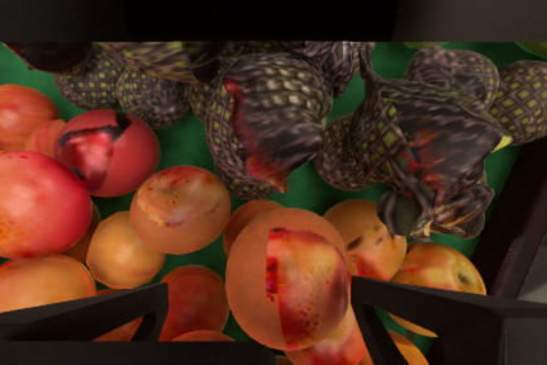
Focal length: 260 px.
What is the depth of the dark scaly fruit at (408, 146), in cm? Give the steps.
True size ≈ 8.0 cm
Endpoints: (376, 211), (439, 86)
Size in the image = √((439 - 376)² + (211 - 86)²) = 140 px
Depth = focal length · true size / size in the image = 260 · 8.0 / 140 = 14.9 cm
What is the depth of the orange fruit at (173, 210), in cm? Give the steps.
True size ≈ 7.7 cm
Endpoints: (130, 210), (230, 210)
Size in the image = 230 - 130 = 100 px
Depth = focal length · true size / size in the image = 260 · 7.7 / 100 = 20.0 cm
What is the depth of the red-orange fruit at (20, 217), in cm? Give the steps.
True size ≈ 7.3 cm
Endpoints: (20, 149), (20, 259)
Size in the image = 259 - 149 = 110 px
Depth = focal length · true size / size in the image = 260 · 7.3 / 110 = 17.3 cm
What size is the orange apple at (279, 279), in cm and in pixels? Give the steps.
True size ≈ 6.4 cm
Endpoints: (225, 279), (346, 279)
Size in the image = 346 - 225 = 121 px
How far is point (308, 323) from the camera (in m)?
0.123
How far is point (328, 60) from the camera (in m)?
0.233
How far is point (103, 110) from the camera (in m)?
0.209
